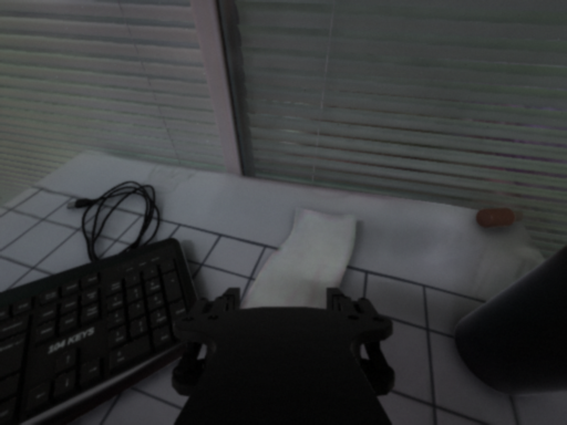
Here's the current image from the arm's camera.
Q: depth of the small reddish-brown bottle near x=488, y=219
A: It's about 34.1 centimetres away.
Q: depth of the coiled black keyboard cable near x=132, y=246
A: It's about 31.5 centimetres away.
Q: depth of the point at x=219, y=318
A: It's about 10.0 centimetres away.
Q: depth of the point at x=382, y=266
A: It's about 31.2 centimetres away.
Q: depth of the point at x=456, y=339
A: It's about 24.2 centimetres away.
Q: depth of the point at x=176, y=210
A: It's about 37.9 centimetres away.
